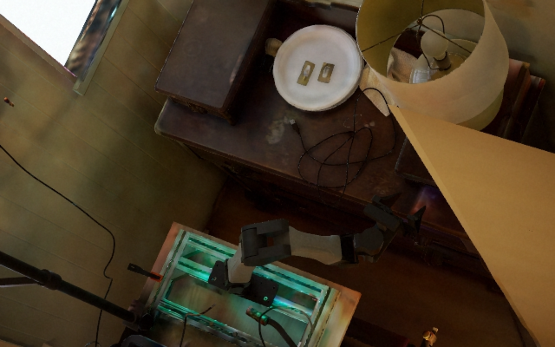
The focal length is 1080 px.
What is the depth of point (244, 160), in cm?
310.4
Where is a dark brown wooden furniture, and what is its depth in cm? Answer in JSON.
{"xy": [228, 65], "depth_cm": 307.3}
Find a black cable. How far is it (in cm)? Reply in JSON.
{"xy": [297, 128], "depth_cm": 307.2}
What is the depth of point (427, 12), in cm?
258.6
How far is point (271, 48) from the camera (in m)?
3.135
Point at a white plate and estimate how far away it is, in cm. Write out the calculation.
Pixel: (337, 50)
Edges: (273, 67), (359, 67)
Size in pixels = 359 - 273 = 86 px
True size ≈ 25.5 cm
Distance = focal length · true size / size in pixels = 1080 · 25.5 / 86 = 320.2 cm
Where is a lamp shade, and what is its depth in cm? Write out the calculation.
Pixel: (454, 102)
Edges: (365, 62), (509, 62)
Size in pixels = 509 - 365 = 144 px
True size ≈ 32.8 cm
Distance = focal length · true size / size in pixels = 1080 · 32.8 / 144 = 246.0 cm
